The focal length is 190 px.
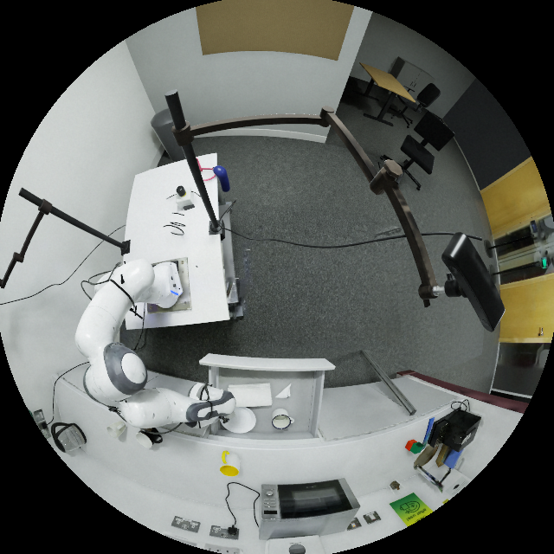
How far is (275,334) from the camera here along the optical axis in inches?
62.39

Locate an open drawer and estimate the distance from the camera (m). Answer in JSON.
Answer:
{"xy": [307, 376], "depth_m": 0.879}

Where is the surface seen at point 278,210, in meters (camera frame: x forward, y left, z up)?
(1.783, -0.012, 0.631)

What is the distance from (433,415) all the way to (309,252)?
1618 millimetres

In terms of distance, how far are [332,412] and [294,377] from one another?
448 millimetres

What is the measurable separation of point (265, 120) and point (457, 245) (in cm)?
46.9

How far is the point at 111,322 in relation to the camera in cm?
33.8

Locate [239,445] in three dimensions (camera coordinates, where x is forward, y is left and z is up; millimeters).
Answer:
(634, 170, -759)

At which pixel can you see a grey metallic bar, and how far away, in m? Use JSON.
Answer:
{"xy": [381, 372], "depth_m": 1.211}

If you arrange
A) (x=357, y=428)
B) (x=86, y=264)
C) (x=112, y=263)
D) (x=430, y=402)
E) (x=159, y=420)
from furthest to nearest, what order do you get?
(x=112, y=263) → (x=86, y=264) → (x=430, y=402) → (x=357, y=428) → (x=159, y=420)

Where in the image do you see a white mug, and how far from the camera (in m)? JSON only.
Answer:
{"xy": [284, 421], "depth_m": 0.799}

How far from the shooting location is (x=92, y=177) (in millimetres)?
899

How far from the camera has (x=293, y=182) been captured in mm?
1856

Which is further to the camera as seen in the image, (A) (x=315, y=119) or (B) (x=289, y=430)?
(B) (x=289, y=430)

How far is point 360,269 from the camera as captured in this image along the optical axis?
1738mm

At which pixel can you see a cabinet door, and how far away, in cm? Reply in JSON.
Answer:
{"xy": [350, 403], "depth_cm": 107.7}

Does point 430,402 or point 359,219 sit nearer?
point 430,402

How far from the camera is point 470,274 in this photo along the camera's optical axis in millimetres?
157

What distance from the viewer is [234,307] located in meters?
1.460

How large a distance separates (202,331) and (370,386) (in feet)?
5.009

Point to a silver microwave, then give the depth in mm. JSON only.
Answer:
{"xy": [333, 489], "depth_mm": 503}

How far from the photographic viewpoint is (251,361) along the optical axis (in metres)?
0.828
